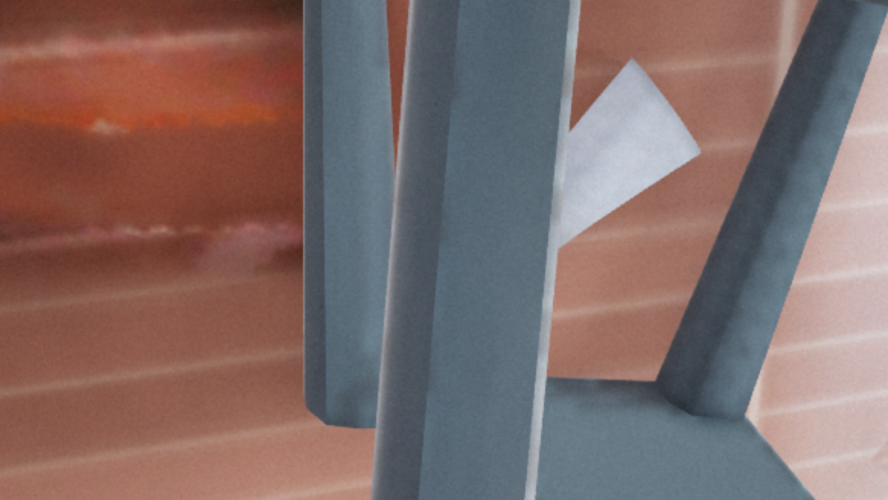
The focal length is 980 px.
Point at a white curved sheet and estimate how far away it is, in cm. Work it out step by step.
Pixel: (651, 139)
Opposite edges: (578, 122), (630, 199)
Size in pixels = sqrt((630 - 578)^2 + (199 - 122)^2) = 93 px
Physical size ≈ 4.3 cm
Depth = focal length * physical size / size in pixels = 980 * 4.3 / 93 = 45.3 cm
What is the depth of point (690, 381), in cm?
49.5
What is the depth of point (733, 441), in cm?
48.0
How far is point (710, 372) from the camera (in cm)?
48.9
